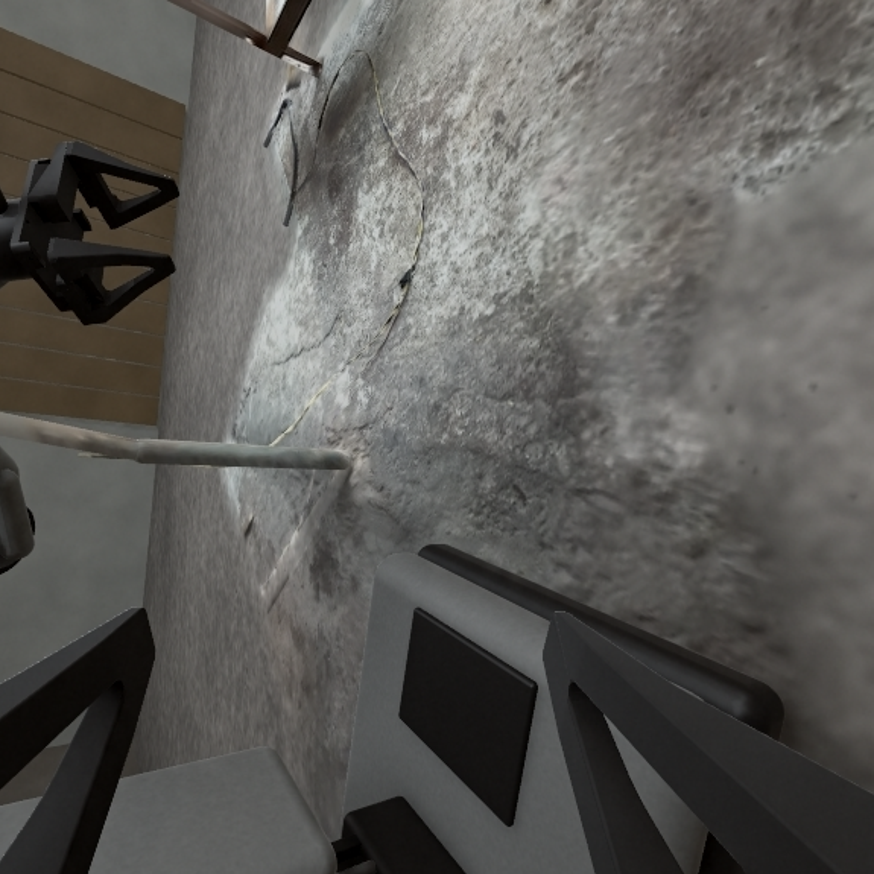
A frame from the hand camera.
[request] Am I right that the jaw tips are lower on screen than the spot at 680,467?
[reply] Yes.
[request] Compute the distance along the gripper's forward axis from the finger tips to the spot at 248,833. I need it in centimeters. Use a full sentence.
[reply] In the pointing direction, the distance still to close between the jaws and the spot at 248,833 is 15.5 cm.
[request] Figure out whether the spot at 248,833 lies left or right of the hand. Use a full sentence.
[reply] Aligning the TCP with the spot at 248,833 requires a shift to the left.
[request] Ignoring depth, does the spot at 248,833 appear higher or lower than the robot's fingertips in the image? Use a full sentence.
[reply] In the image, the spot at 248,833 appears lower than the robot's fingertips.
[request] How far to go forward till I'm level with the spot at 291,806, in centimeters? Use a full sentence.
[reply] Counting only the direction the gripper points, the spot at 291,806 is ahead of the jaw tips by 18.5 cm.
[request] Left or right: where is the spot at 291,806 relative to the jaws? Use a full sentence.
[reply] In the photo, the spot at 291,806 is found to the left of the gripper.
